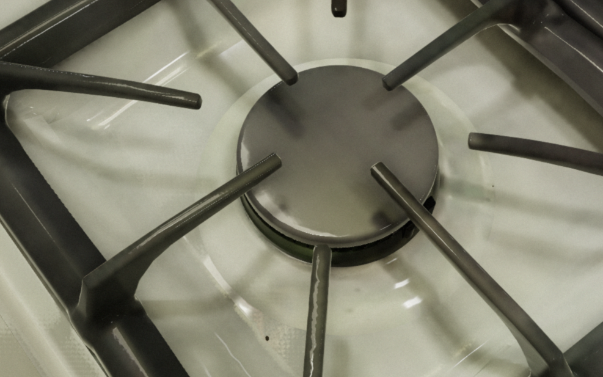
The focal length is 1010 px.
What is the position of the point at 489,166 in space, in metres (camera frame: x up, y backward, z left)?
(0.009, -0.418, -0.078)

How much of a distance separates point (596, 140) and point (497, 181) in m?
0.049

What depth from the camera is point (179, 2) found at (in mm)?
447

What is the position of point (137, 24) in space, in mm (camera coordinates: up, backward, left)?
(71, -441, 71)

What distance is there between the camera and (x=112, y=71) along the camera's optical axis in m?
0.441

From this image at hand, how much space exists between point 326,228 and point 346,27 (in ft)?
0.388

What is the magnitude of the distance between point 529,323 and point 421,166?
0.270 ft

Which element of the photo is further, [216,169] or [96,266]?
[216,169]

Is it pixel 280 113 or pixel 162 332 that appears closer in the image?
pixel 162 332

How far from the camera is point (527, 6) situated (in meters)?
0.400

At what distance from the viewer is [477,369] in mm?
376

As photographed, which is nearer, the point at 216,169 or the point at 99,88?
the point at 99,88

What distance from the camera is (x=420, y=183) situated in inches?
15.11

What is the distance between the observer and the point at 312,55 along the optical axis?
0.447 metres

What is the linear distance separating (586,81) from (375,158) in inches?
3.54

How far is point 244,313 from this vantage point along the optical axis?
0.393 m

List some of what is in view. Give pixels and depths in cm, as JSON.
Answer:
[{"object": "grate", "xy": [16, 202], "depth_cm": 38.2}]

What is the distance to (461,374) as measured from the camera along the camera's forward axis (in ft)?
1.238
